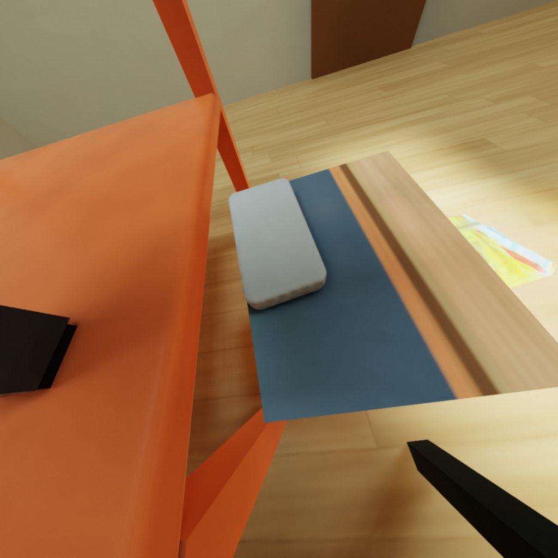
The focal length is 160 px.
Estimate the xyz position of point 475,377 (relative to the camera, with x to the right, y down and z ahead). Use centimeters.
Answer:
(10.4, 5.3, 8.7)

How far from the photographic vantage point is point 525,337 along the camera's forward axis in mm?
90

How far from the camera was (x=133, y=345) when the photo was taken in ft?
0.334

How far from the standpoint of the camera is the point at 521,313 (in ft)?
0.314

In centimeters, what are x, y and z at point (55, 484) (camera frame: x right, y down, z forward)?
(-10.5, 9.7, 7.7)

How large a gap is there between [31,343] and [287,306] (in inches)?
6.02

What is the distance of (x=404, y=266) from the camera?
0.120m

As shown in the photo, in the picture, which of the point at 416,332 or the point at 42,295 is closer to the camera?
the point at 416,332

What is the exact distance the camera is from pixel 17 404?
3.85 inches

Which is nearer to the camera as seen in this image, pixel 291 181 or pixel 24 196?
pixel 291 181

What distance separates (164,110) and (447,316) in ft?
1.720

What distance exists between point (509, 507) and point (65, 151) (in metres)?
0.859

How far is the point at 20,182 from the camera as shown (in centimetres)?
27.2

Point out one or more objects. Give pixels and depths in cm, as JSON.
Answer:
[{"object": "light grey rounded slab", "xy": [273, 275], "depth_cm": 11.5}]

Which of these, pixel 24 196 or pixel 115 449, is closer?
pixel 115 449

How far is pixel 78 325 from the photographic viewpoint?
4.60 inches

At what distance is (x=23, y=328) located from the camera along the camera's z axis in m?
0.093

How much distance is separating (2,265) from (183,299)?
8.97 inches
